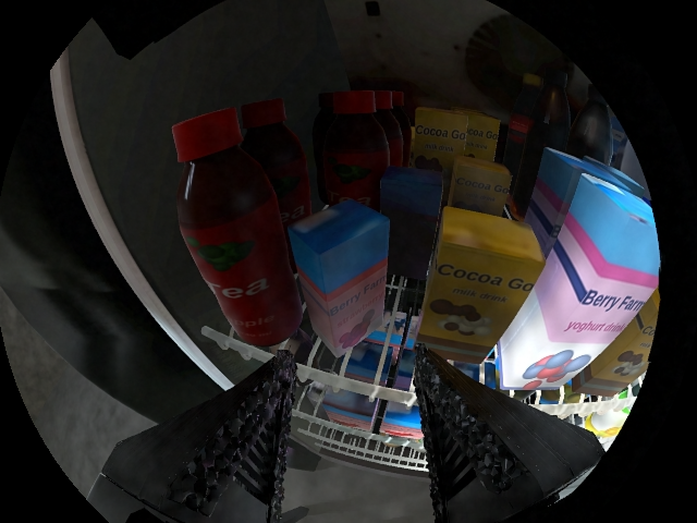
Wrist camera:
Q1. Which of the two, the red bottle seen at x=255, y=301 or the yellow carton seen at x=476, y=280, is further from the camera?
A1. The more distant is the red bottle.

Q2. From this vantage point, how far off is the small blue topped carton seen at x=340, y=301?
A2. About 4.4 inches from the camera.

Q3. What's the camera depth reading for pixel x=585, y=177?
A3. 2.4 inches or so.

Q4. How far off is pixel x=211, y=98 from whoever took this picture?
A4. Roughly 4.5 inches from the viewpoint.

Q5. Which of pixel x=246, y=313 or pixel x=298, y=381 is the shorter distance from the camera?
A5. The closer one is pixel x=246, y=313.

